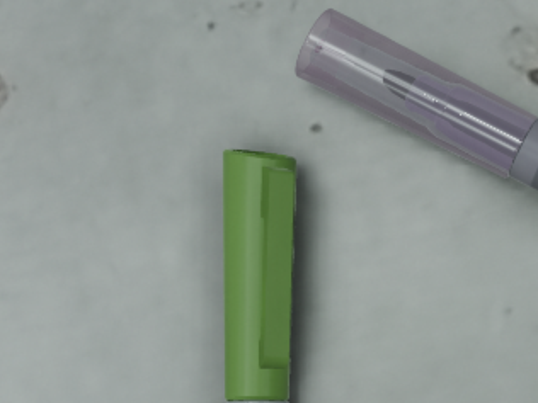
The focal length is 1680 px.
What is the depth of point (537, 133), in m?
0.27
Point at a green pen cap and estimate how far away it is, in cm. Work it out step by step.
Location: (273, 196)
Edge pixels: (259, 151), (259, 399)
Apparent size = 399 - 151 = 248 px
Physical size ≈ 4.0 cm
Depth = focal length · physical size / apparent size = 1680 · 4.0 / 248 = 27.1 cm
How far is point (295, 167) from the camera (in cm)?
28.1
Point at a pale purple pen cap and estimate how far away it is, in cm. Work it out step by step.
Location: (433, 114)
Edge pixels: (306, 38), (520, 145)
Apparent size = √((520 - 306)² + (145 - 38)²) = 239 px
Physical size ≈ 4.0 cm
Depth = focal length · physical size / apparent size = 1680 · 4.0 / 239 = 28.1 cm
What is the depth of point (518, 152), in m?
0.27
